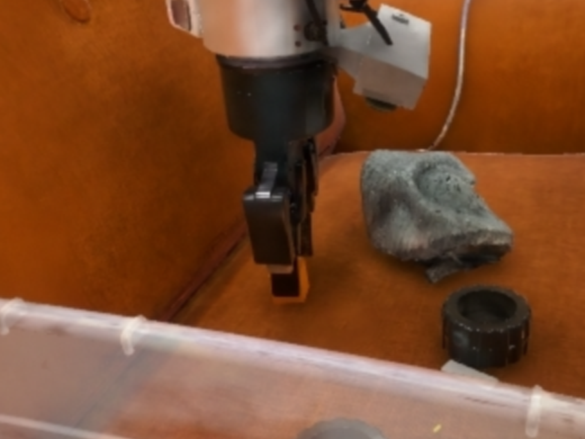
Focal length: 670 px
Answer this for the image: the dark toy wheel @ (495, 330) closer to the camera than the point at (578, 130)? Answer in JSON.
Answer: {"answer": true}
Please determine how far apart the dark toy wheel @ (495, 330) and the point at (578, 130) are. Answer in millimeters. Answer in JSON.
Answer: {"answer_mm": 419}
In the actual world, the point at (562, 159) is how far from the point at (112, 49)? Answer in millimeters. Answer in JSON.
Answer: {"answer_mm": 478}
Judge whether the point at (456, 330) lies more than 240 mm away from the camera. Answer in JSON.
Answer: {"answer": true}
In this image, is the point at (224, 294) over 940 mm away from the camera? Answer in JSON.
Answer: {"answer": false}
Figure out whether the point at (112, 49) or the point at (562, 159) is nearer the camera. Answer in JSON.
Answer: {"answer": "point at (112, 49)"}
